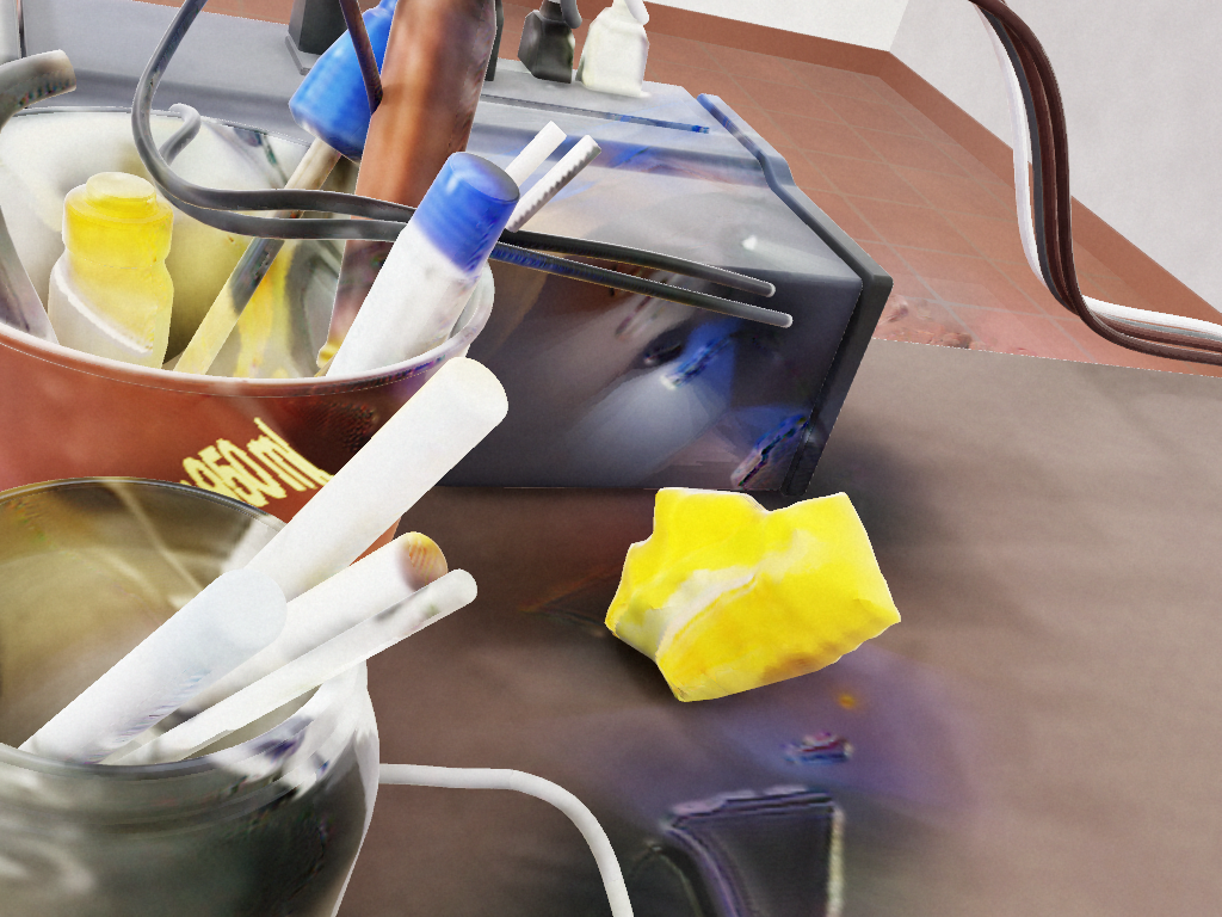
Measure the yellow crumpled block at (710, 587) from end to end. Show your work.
True span: about 7.6 cm
Endpoints: (606, 616), (871, 543)
Span in the image = sqrt((871 - 606)^2 + (616 - 543)^2) = 275 px
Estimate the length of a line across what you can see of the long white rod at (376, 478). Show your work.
True span: about 1.2 cm
Endpoints: (353, 456), (407, 509)
Span in the image = sqrt((407 - 353)^2 + (509 - 456)^2) = 76 px
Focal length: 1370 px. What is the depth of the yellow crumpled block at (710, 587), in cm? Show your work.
Distance from the camera = focal length * true span / span in the image = 1370 * 7.6 / 275 = 37.9 cm
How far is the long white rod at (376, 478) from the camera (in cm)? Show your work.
Distance from the camera = focal length * true span / span in the image = 1370 * 1.2 / 76 = 21.6 cm
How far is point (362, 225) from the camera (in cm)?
28.7
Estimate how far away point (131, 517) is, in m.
0.240
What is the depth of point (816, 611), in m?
0.360
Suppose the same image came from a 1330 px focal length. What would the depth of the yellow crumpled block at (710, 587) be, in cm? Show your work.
Distance from the camera = focal length * true span / span in the image = 1330 * 7.6 / 275 = 36.8 cm
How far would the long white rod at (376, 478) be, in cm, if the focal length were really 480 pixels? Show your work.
Distance from the camera = focal length * true span / span in the image = 480 * 1.2 / 76 = 7.6 cm
